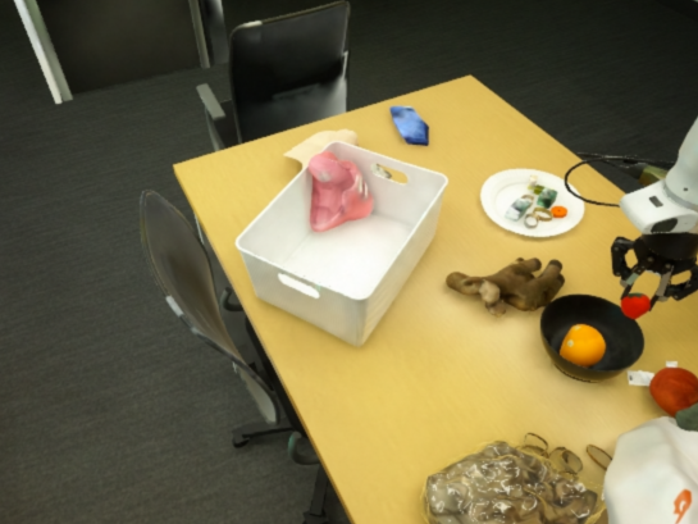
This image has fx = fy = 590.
farther target (the white plate at (500, 196), the spot at pixel (402, 333)):
white plate at (500, 196)
farther target (the spot at pixel (619, 354), the spot at pixel (464, 101)):
spot at pixel (464, 101)
farther target (the white plastic bin at (315, 272), the spot at pixel (397, 99)):
spot at pixel (397, 99)
farther target (the chair at (178, 250), the spot at pixel (621, 282)):
chair at (178, 250)
the spot at pixel (311, 183) depth value (m):
1.3
